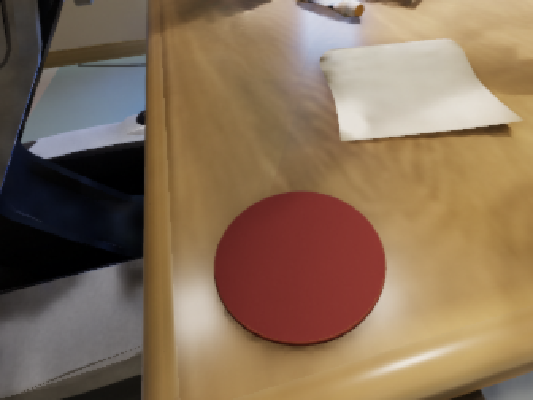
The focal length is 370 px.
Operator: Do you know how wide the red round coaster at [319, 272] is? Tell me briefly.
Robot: Somewhere near 3.5 in.
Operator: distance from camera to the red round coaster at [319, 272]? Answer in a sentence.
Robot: That's 7.4 in.
